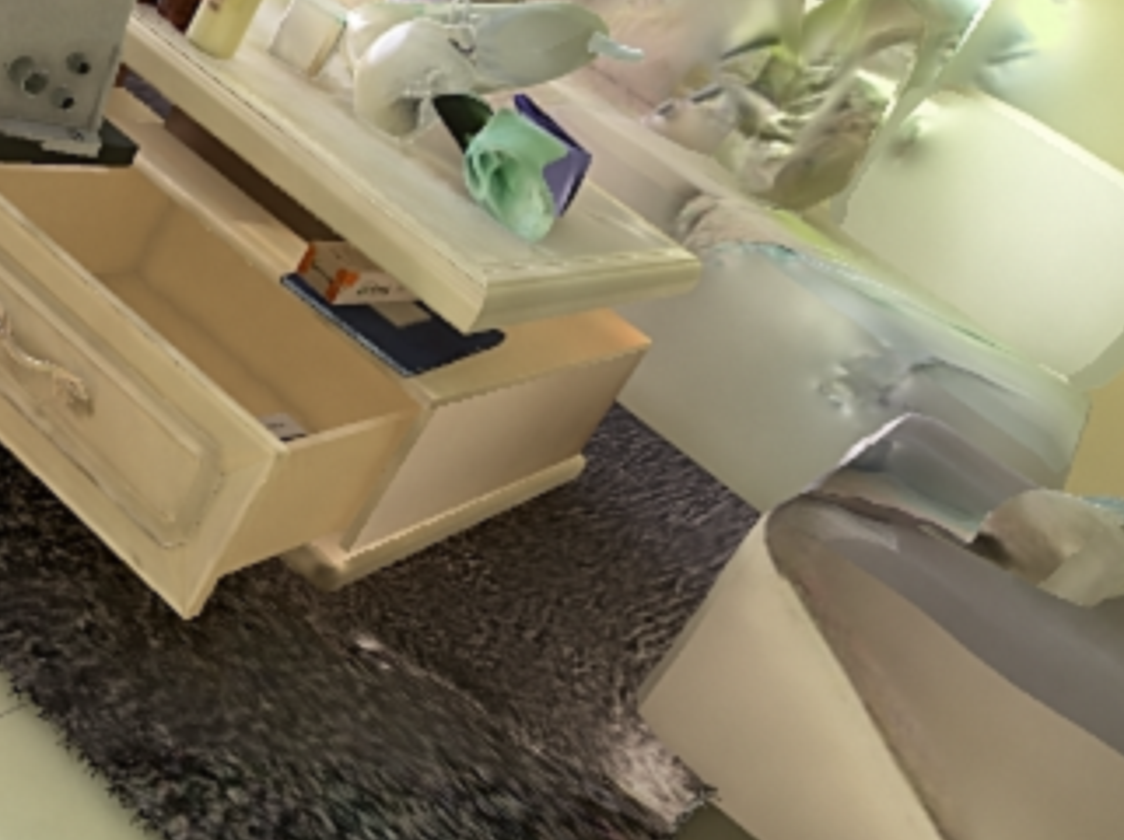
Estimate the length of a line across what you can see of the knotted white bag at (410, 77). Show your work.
Actual span ≈ 17.2 cm
Edge pixels: (368, 120), (468, 19)
Span in pixels = √((468 - 368)² + (120 - 19)²) = 142 px
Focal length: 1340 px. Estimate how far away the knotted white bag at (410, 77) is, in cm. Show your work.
Distance = focal length × actual span / span in pixels = 1340 × 17.2 / 142 = 162.3 cm
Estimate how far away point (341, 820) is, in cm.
121.4
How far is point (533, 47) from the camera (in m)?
1.638
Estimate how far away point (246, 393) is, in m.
1.615
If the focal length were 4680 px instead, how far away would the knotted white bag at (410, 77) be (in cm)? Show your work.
Distance = focal length × actual span / span in pixels = 4680 × 17.2 / 142 = 566.9 cm
